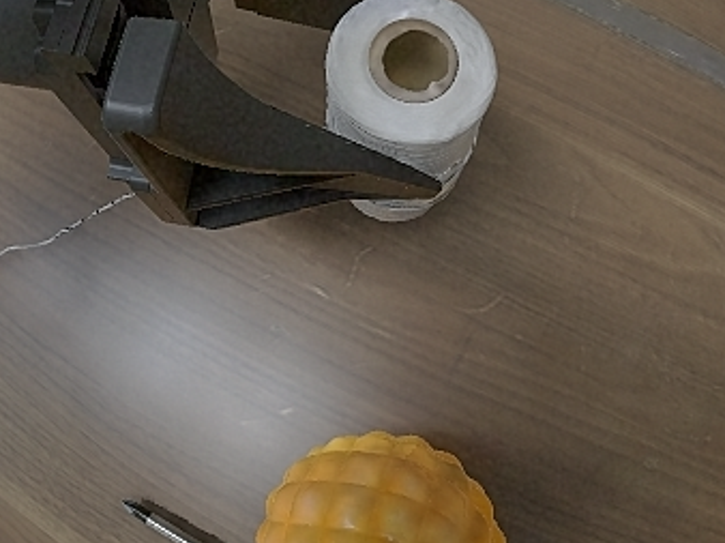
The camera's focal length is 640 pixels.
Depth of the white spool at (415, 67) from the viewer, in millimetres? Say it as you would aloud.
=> one hundred ninety-six millimetres
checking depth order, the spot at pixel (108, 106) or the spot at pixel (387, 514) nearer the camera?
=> the spot at pixel (108, 106)
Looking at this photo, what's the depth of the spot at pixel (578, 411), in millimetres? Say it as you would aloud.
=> two hundred sixty-seven millimetres
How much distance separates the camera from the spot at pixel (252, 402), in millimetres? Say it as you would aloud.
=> two hundred seventy-one millimetres
